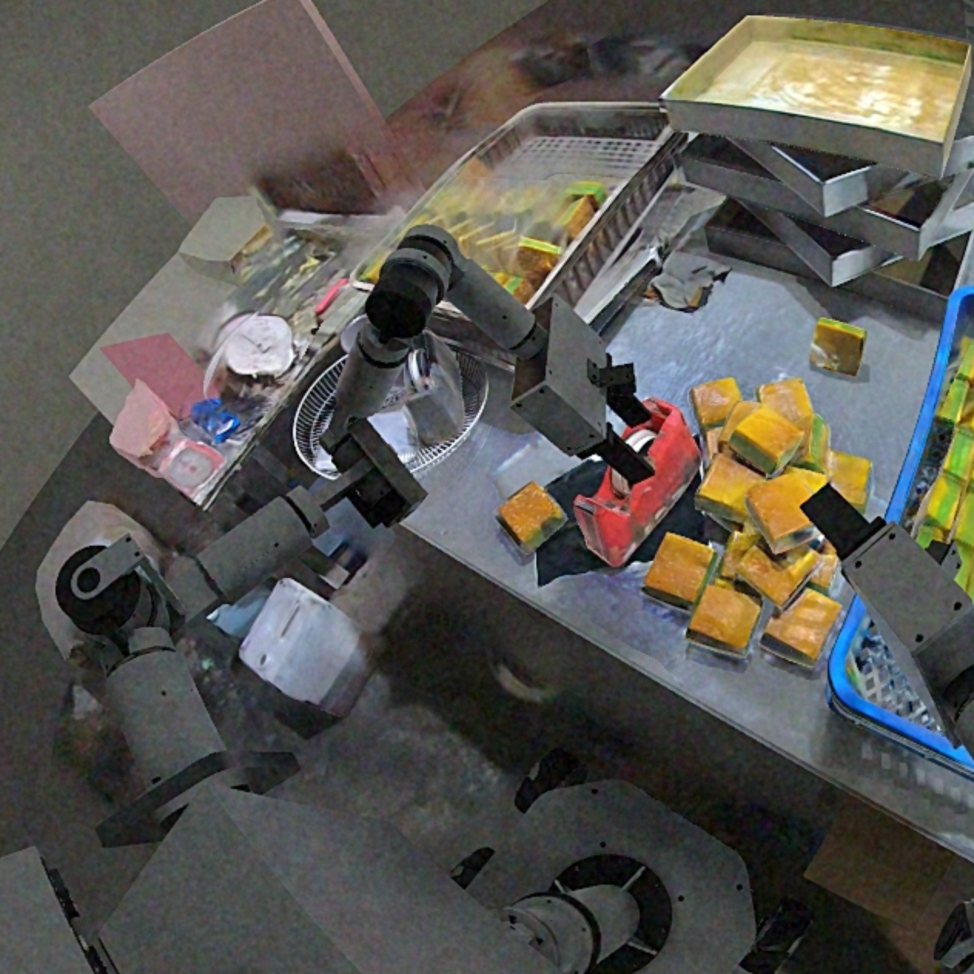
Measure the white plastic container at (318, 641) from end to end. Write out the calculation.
Real size ≈ 35.5 cm
Edges: (255, 618), (360, 679)
Apparent size = sqrt((360 - 255)^2 + (679 - 618)^2) = 121 px
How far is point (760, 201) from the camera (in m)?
0.893
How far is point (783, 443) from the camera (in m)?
0.721
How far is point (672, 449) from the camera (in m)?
0.793
